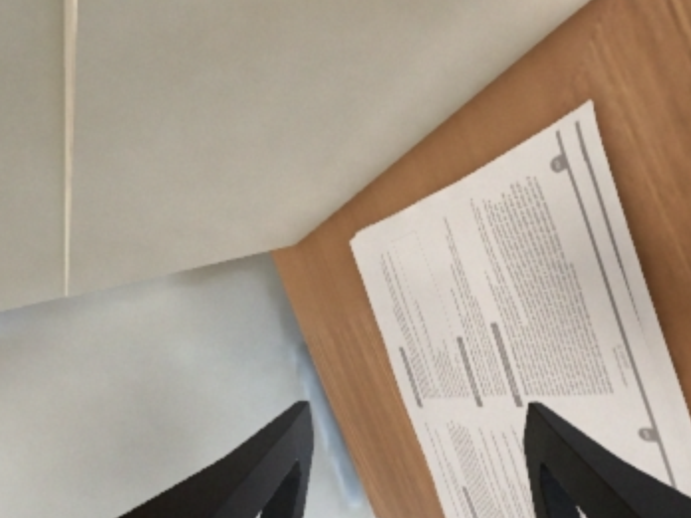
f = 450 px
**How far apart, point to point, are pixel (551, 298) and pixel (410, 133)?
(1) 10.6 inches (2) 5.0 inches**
(2) 5.0 inches

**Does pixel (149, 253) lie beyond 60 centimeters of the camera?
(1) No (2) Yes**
(1) No

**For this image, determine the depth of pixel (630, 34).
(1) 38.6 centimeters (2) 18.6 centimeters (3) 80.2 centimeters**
(2) 18.6 centimeters

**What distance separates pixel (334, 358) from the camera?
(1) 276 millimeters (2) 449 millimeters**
(2) 449 millimeters

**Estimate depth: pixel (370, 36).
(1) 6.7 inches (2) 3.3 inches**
(1) 6.7 inches

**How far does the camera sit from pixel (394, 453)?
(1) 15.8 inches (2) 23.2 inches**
(1) 15.8 inches

